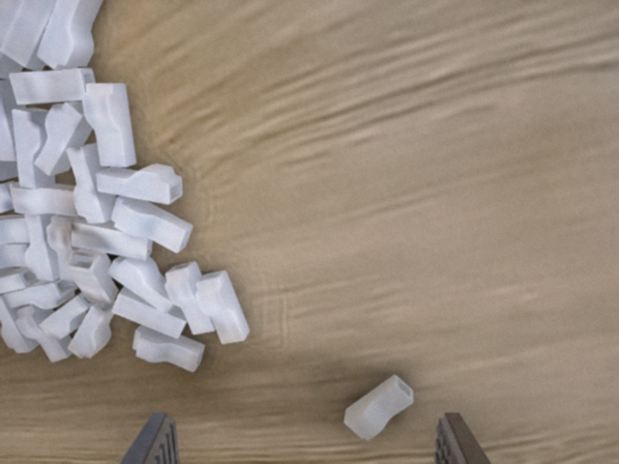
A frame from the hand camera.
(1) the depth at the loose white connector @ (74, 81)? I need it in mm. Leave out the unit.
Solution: 137
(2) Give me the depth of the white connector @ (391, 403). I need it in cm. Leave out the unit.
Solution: 15.5
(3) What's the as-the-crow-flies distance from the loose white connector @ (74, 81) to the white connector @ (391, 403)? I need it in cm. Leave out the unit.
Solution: 15.4
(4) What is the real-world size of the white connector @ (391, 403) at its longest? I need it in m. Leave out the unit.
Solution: 0.027
